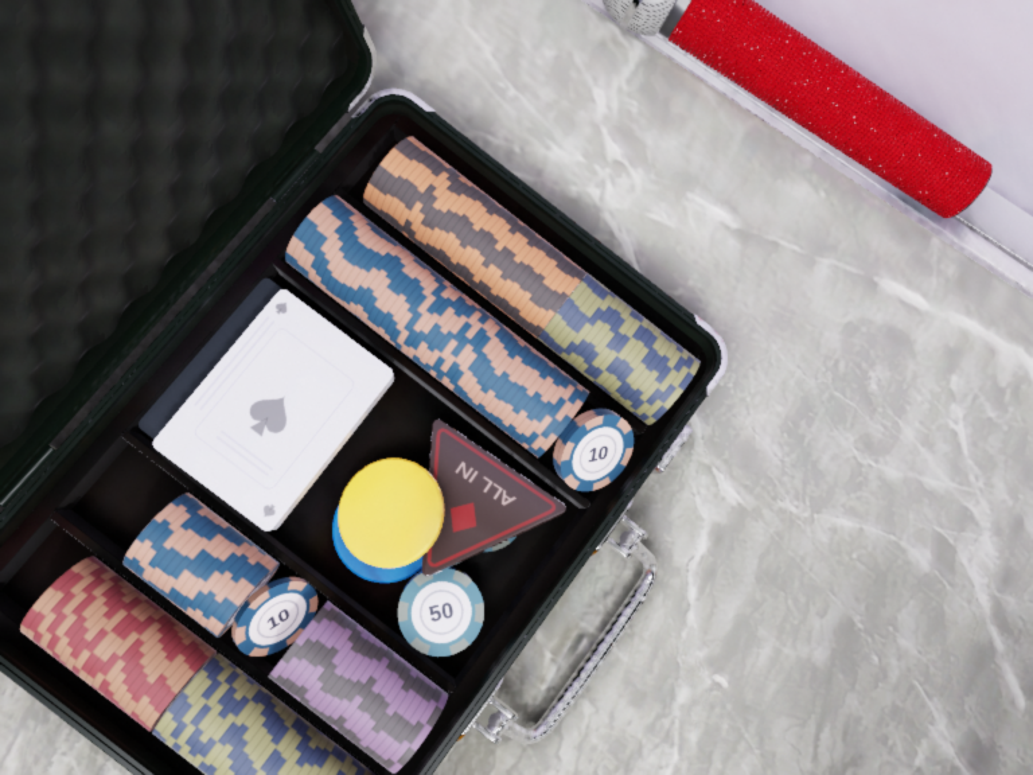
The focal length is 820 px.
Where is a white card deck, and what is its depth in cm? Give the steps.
Location: (293, 359)
Edge pixels: (210, 490), (338, 328)
Apparent size = sqrt((338 - 210)^2 + (490 - 328)^2) = 206 px
Actual size: about 8.9 cm
Depth = focal length * actual size / apparent size = 820 * 8.9 / 206 = 35.4 cm
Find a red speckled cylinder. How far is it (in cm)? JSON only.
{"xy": [848, 96], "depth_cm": 42.0}
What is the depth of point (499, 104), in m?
0.43
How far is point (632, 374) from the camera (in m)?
0.37
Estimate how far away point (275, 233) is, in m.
0.38
